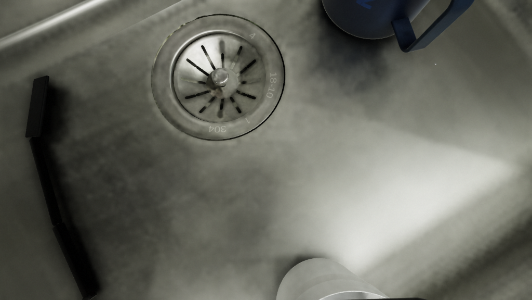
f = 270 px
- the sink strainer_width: 8 cm
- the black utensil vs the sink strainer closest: the black utensil
